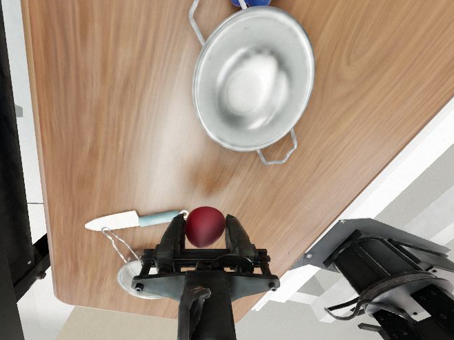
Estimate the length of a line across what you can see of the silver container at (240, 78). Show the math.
True size ≈ 9.8 cm
Endpoints: (192, 78), (315, 78)
Size in the image = 315 − 192 = 123 px
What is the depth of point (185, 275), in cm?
10.5
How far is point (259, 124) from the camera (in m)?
0.168
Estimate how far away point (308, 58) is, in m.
0.125
